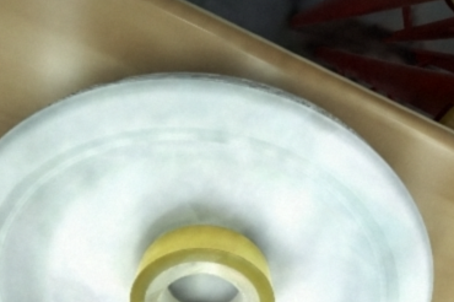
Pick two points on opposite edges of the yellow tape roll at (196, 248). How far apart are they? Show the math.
True size ≈ 4.4 cm
Opposite edges: (131, 290), (273, 290)
Apparent size = 273 − 131 = 142 px
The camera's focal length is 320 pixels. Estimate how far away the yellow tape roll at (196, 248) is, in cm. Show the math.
Depth = focal length × true size / apparent size = 320 × 4.4 / 142 = 9.9 cm
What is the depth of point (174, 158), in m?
0.095
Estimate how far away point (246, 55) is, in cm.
9.2
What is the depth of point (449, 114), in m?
0.417
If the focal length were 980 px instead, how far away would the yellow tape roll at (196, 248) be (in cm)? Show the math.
Depth = focal length × true size / apparent size = 980 × 4.4 / 142 = 30.4 cm
